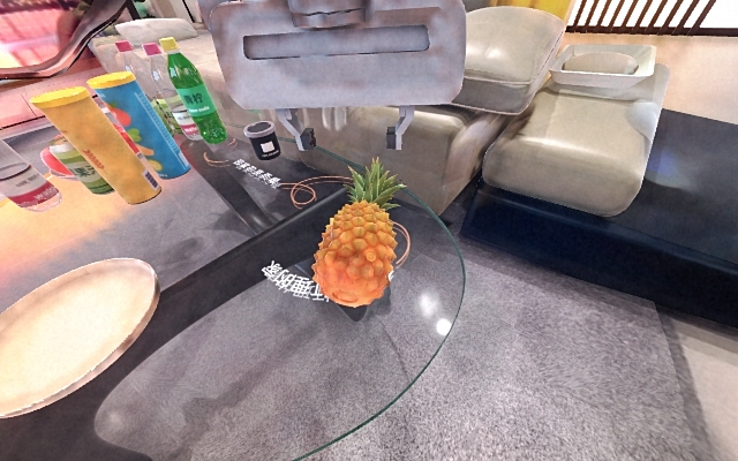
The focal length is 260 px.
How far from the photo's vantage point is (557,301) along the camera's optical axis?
2.327 feet

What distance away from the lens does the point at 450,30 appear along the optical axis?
0.573ft

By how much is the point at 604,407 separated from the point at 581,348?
4.73 inches

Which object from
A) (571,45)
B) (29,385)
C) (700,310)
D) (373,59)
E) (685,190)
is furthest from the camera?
(571,45)

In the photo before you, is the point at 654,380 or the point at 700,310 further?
the point at 700,310

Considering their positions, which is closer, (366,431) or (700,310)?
(366,431)

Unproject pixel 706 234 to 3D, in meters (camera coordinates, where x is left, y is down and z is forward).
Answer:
(-0.811, 0.010, 0.618)

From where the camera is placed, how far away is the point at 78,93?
1.335ft

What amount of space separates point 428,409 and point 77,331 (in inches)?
24.04

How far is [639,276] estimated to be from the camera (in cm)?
67.2

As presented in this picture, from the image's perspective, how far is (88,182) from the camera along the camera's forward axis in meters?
0.530

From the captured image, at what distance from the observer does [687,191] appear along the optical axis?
0.701m

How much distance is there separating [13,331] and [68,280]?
7.4 cm

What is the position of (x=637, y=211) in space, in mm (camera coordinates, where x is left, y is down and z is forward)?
(-688, -49, 660)

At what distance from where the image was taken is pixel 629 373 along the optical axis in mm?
578

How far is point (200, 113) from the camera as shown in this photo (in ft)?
2.090

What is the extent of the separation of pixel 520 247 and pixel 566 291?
16.5cm
